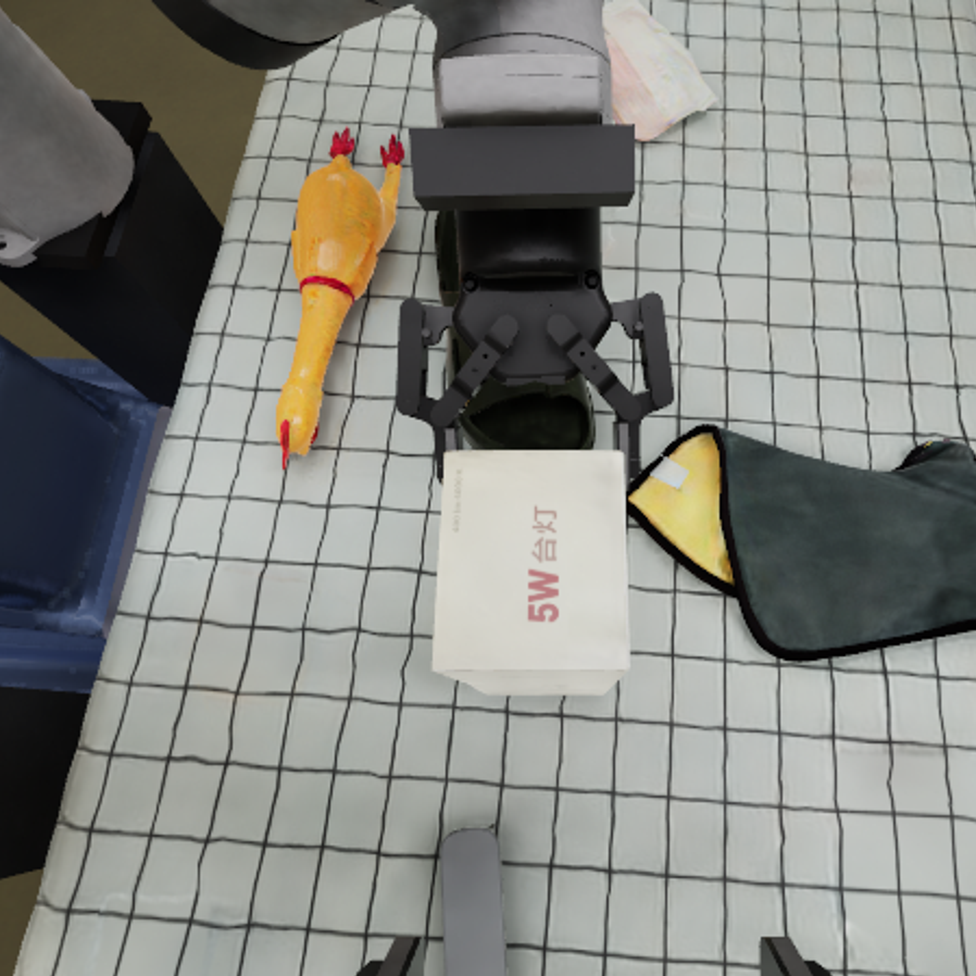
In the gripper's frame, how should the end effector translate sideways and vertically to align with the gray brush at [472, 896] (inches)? left: 2.5, down: 3.7
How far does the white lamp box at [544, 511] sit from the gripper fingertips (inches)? 6.7
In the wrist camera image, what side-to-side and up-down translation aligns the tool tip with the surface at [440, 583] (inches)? left: 2.4, up: 3.8
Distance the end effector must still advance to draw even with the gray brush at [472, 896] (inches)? 9.0
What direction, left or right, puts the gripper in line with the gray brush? left
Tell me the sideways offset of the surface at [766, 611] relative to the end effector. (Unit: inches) right: 5.2
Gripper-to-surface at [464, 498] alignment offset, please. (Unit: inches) left: 2.1, up: 5.2
